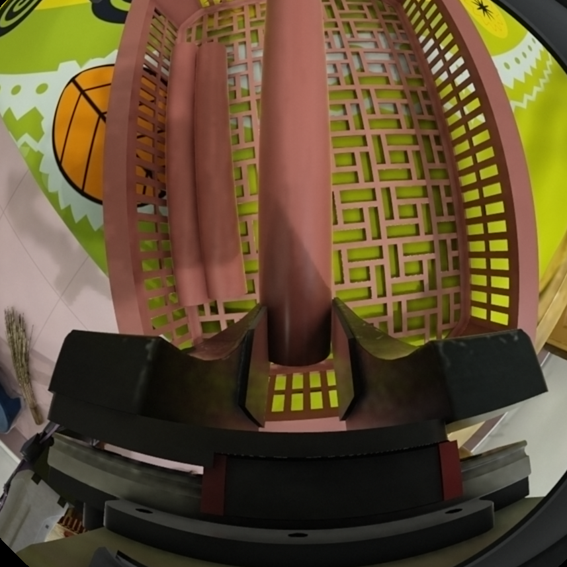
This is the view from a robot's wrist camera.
Which is closer: the pinkish red tube located at <229, 259>, the twig broom located at <22, 354>?
Answer: the pinkish red tube
Which is closer: pixel <247, 60>, pixel <421, 482>?
Answer: pixel <421, 482>
Which is closer: pixel <337, 110>, pixel <544, 148>?
Answer: pixel <337, 110>
